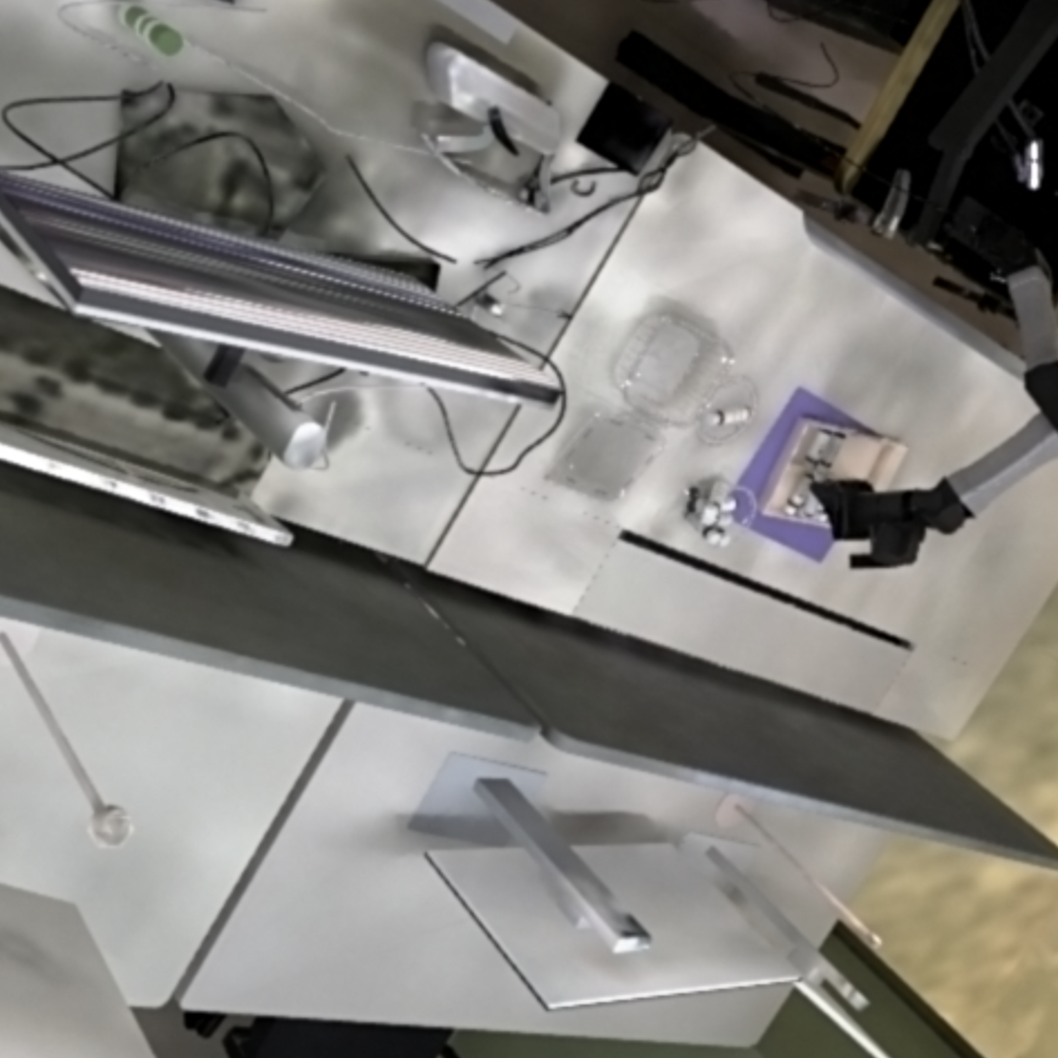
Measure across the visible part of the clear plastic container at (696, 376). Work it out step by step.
Physical size ≈ 32.7 cm
Edges: (588, 496), (700, 325)
Apparent size = √((700 - 588)² + (496 - 325)²) = 204 px
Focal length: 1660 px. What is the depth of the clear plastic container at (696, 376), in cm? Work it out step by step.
Distance from the camera = focal length × physical size / apparent size = 1660 × 32.7 / 204 = 266.1 cm
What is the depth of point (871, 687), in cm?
334.9
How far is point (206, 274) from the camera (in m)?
1.73
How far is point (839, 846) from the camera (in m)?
3.56
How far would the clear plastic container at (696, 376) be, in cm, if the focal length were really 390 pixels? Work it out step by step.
Distance from the camera = focal length × physical size / apparent size = 390 × 32.7 / 204 = 62.5 cm
